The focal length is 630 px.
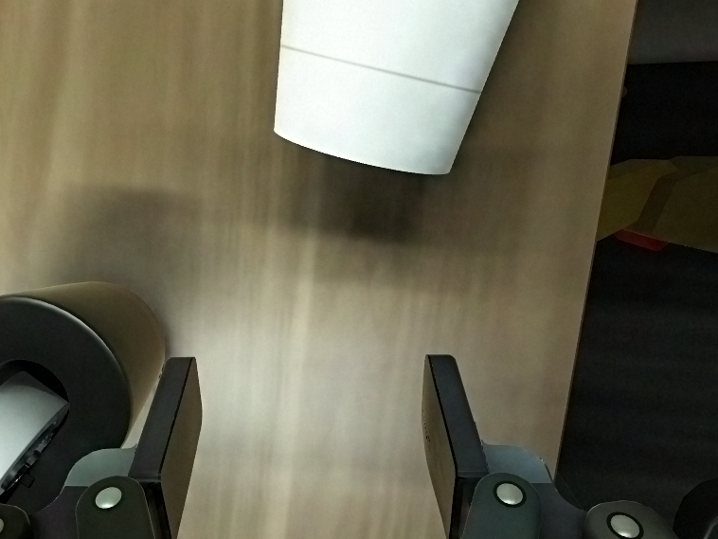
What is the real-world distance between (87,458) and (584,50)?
0.701ft

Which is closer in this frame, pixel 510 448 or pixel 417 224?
pixel 510 448

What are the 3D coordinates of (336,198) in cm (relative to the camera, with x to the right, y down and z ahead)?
(-0.9, -2.8, 24.4)

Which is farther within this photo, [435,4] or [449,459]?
[435,4]

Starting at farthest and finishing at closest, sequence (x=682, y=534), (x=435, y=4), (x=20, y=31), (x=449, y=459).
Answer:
(x=682, y=534), (x=20, y=31), (x=435, y=4), (x=449, y=459)

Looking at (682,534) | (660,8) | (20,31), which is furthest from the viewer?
(660,8)

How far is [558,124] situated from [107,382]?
0.600ft

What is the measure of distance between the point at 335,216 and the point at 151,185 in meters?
0.073

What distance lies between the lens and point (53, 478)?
0.200m

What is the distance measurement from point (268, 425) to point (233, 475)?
0.088 ft

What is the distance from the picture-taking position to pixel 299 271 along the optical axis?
0.817 feet

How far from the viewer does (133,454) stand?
4.95 inches

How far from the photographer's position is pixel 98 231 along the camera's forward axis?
0.244m

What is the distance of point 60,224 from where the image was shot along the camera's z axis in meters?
0.243

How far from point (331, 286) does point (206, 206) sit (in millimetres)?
59

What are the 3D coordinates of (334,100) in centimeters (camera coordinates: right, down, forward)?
(-0.7, -4.8, 17.7)

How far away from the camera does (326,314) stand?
25.2 centimetres

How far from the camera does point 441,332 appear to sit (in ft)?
0.836

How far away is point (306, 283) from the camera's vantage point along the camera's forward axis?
9.84 inches

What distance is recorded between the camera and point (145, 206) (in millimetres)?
243

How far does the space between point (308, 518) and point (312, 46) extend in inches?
7.56

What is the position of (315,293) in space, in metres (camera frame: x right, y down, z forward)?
(-0.017, 0.009, 0.251)

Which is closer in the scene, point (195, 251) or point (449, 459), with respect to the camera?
point (449, 459)
